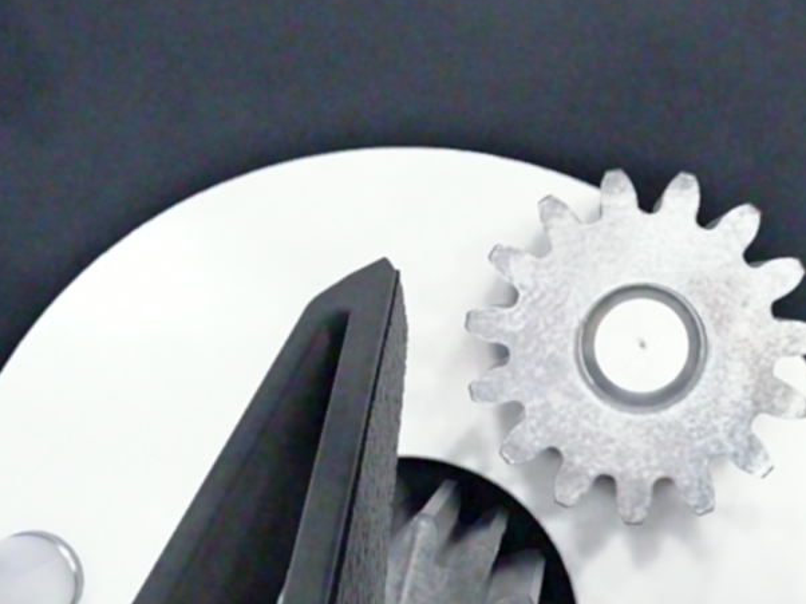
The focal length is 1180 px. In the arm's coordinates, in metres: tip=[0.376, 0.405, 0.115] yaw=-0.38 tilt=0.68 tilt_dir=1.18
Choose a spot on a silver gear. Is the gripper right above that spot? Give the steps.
Silver gear: pixel (546, 376)
Spot straight below the gripper: (673, 269)
Gap right in the picture ≈ -0.015 m
Gap up in the picture ≈ -0.013 m
Picture right, in the arm's axes = (cos(yaw), sin(yaw)) = (cos(-0.38), sin(-0.38)) = (0.929, -0.371)
Picture up, in the arm's axes = (-sin(yaw), cos(yaw)) = (0.371, 0.929)
Move = gap right · picture right + gap up · picture up = -0.015 · (0.929, -0.371) + (-0.013) · (0.371, 0.929) = (-0.019, -0.007) m
Goal = tip + move = (0.376, 0.405) + (-0.019, -0.007) = (0.357, 0.398) m
Length of the move = √((-0.019)² + (-0.007)²) = 0.02025 m
Lined up (within 0.02 m)? 0.02025 ≥ 0.02, so no
